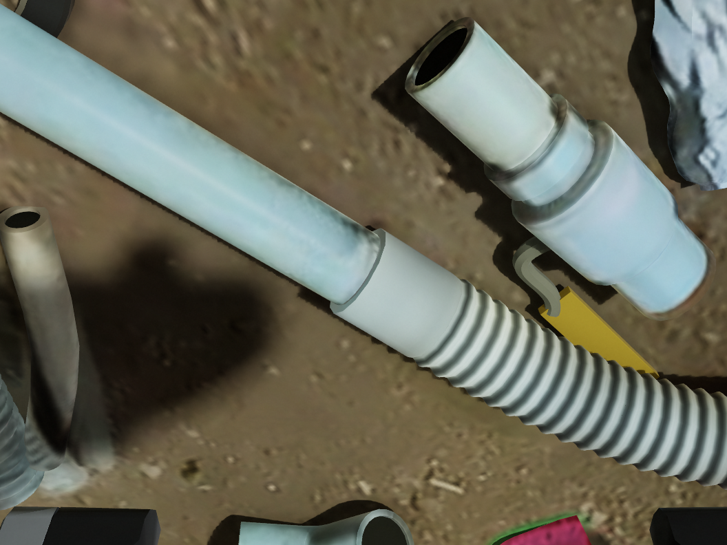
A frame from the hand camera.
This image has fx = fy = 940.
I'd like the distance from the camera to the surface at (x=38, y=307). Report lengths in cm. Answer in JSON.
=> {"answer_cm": 36.5}
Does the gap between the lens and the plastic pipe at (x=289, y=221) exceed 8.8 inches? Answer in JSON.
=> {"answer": true}
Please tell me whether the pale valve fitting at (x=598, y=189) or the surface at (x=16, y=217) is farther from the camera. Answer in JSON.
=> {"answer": "surface at (x=16, y=217)"}
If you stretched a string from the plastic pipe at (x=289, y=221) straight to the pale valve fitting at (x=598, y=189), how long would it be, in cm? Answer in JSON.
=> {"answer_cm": 10.1}
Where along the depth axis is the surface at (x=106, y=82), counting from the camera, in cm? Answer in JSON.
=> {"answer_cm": 29.3}
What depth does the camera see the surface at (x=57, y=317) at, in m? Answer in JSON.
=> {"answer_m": 0.371}
